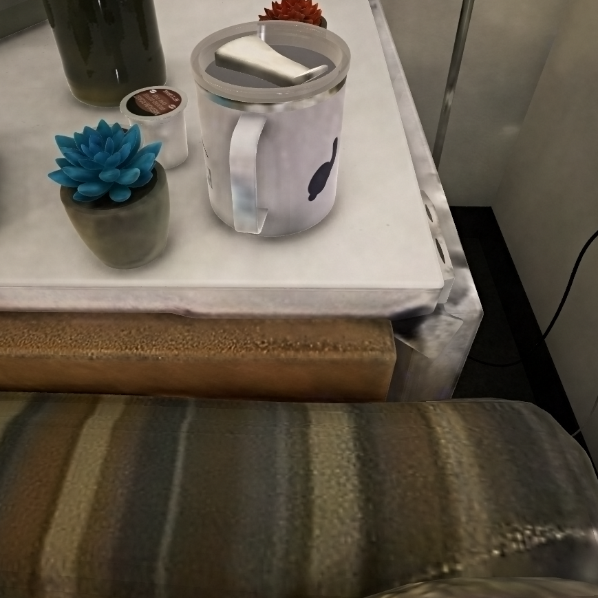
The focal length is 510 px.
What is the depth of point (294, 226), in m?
0.329
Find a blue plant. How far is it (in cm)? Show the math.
Position in the image: (107, 190)
Endpoints: (99, 123), (121, 268)
Size in the image = sqrt((121 - 99)^2 + (268 - 123)^2) = 147 px
Actual size: about 8.6 cm
Distance = focal length * actual size / size in the image = 510 * 8.6 / 147 = 29.8 cm
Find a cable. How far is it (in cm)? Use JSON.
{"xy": [540, 340], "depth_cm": 87.5}
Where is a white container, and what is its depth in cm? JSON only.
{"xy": [274, 144], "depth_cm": 28.3}
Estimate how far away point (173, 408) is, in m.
0.323
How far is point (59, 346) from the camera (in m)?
0.331
